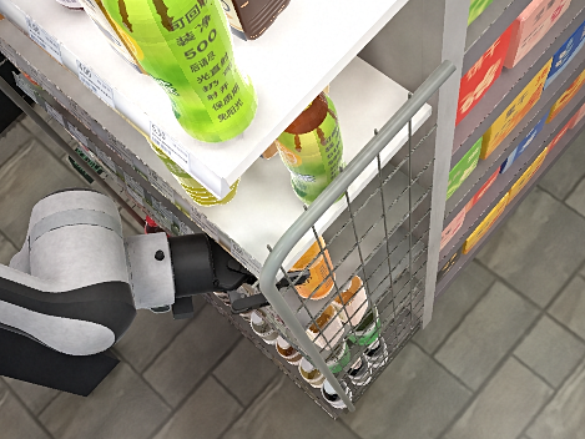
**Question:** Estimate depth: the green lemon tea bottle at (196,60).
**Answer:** 0.43 m

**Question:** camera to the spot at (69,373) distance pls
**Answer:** 1.87 m

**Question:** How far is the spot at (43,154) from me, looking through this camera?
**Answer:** 2.37 m

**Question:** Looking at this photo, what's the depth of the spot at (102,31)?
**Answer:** 0.53 m

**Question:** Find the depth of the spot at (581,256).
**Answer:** 1.96 m

